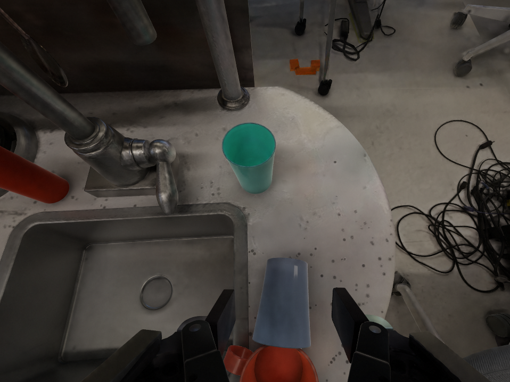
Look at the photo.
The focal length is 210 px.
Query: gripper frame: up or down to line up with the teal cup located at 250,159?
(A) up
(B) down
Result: A
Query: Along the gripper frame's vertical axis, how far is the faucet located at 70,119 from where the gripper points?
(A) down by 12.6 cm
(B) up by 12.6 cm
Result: B
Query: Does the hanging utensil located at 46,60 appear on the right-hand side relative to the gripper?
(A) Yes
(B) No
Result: B
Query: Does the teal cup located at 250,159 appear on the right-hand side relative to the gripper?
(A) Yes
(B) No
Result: B
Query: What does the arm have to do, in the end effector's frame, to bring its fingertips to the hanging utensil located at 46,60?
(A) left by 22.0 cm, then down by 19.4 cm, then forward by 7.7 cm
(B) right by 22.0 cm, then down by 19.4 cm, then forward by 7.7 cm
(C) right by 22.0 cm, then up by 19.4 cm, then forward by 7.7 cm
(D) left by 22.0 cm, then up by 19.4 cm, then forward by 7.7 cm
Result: D
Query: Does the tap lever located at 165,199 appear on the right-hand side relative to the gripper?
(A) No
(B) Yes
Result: A
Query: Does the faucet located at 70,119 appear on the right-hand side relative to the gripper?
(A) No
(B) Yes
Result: A
